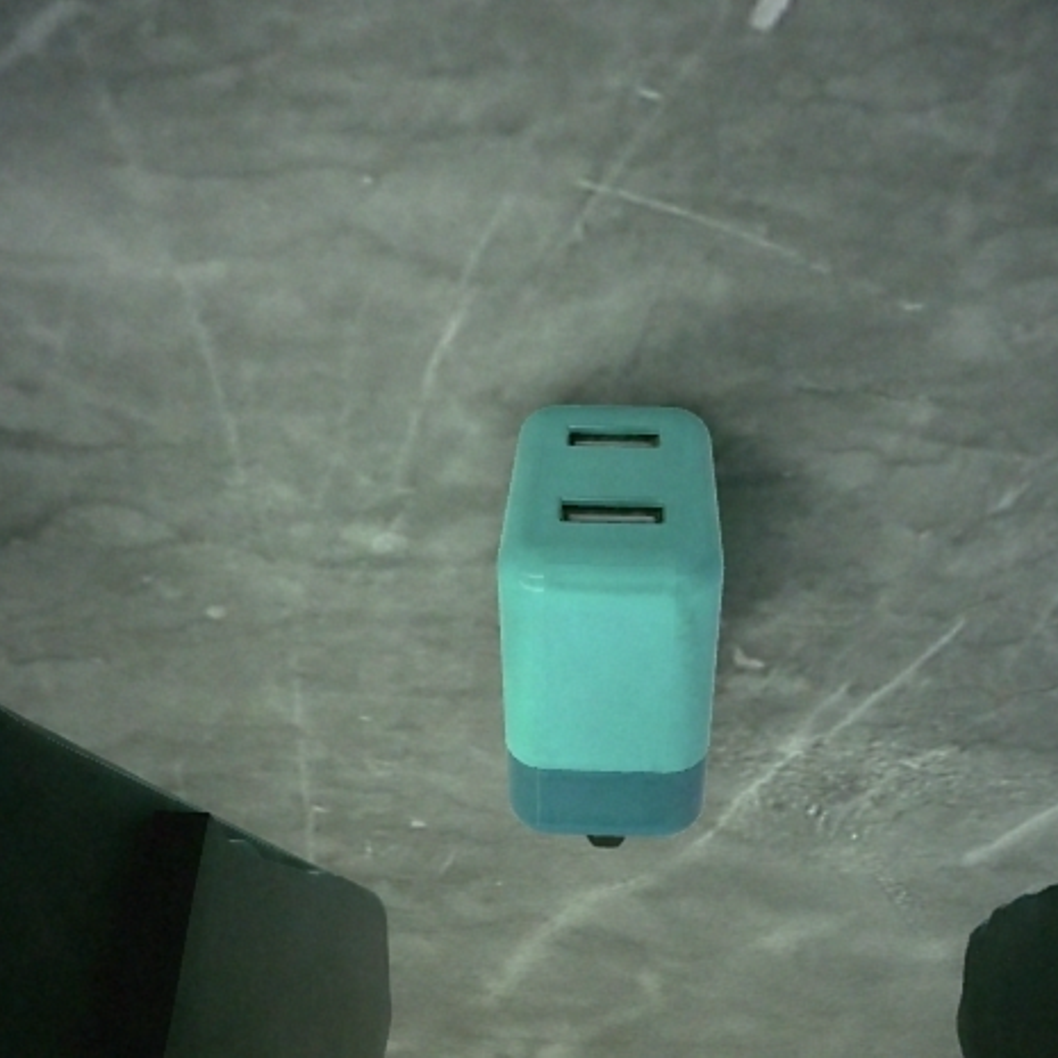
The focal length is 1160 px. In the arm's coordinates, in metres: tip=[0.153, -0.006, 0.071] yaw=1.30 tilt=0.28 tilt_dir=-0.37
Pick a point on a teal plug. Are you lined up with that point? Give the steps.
Teal plug: at (635, 631)
Where the gripper would land: (664, 585)
Error right in the image ≈ -0.003 m
Error up in the image ≈ -0.006 m
Image right, in the arm's axes = (cos(yaw), sin(yaw)) = (cos(1.30), sin(1.30)) = (0.267, 0.964)
Image up, in the arm's axes = (-sin(yaw), cos(yaw)) = (-0.964, 0.267)
Move = error right · image right + error up · image up = -0.003 · (0.267, 0.964) + (-0.006) · (-0.964, 0.267) = (0.005, -0.004) m
Target = tip + move = (0.153, -0.006) + (0.005, -0.004) = (0.158, -0.010) m
Length of the move = √(0.005² + (-0.004)²) = 0.006 m
Lined up (within 0.02 m)? 0.006 < 0.02, so yes
